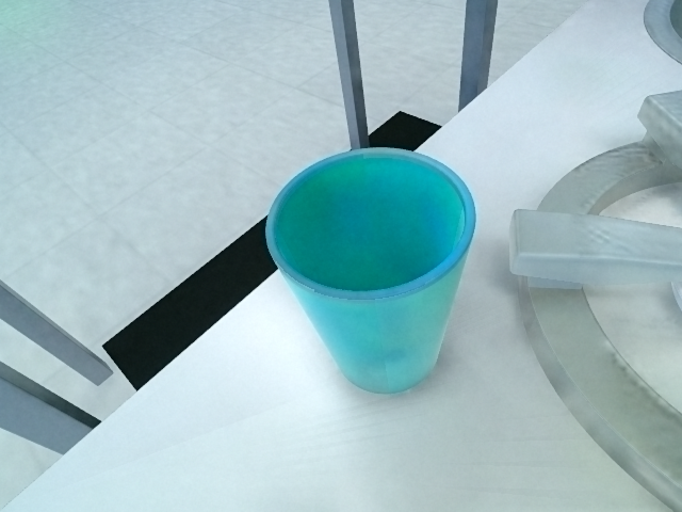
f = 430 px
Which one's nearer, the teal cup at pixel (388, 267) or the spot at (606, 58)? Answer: the teal cup at pixel (388, 267)
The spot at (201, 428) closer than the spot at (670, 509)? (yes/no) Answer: no
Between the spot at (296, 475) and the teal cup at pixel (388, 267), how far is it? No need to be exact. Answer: 6 cm
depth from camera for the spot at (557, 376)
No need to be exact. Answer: 11 cm
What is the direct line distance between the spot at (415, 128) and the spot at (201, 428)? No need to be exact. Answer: 99 cm
